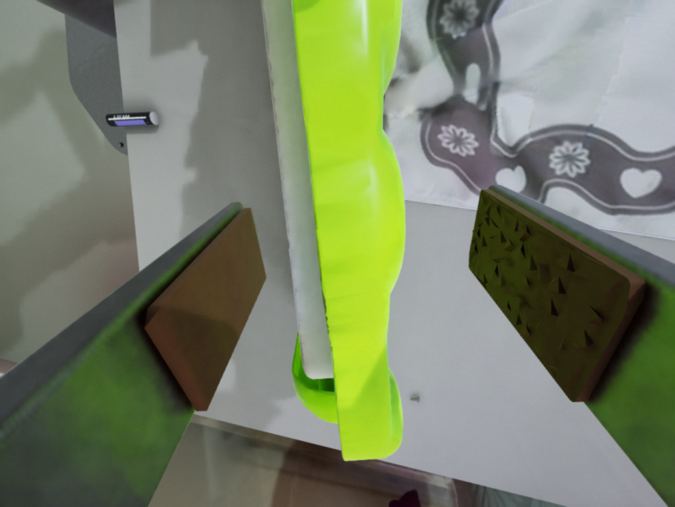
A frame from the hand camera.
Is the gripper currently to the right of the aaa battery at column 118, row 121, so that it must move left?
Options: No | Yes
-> Yes
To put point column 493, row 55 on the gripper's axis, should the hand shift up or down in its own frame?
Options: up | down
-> up
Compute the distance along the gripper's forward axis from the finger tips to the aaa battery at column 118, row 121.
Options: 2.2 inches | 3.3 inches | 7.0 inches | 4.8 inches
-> 7.0 inches
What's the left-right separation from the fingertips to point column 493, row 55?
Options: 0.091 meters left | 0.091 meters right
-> 0.091 meters right
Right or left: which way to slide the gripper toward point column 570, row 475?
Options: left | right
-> right
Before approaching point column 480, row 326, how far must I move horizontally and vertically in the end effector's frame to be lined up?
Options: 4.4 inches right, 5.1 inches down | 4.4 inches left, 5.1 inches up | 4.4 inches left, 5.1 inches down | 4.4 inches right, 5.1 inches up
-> 4.4 inches right, 5.1 inches down
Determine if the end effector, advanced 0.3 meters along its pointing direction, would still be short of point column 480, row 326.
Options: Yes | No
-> No
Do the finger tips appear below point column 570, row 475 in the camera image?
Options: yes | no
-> no
